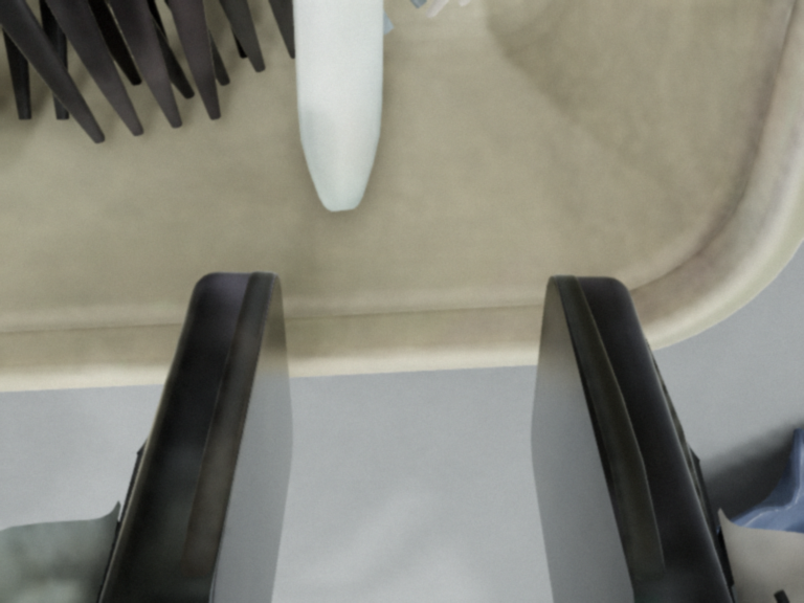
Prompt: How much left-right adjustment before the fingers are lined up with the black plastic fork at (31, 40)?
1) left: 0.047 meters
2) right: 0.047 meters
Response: 1) left: 0.047 meters

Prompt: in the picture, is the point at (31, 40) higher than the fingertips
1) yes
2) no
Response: 1) yes

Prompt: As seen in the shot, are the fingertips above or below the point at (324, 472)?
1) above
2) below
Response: 1) above

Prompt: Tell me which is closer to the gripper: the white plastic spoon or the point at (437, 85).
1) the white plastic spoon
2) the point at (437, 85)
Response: 1) the white plastic spoon

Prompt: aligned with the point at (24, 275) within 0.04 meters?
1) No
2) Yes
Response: 1) No

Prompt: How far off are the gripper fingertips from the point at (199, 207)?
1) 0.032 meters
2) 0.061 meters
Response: 2) 0.061 meters

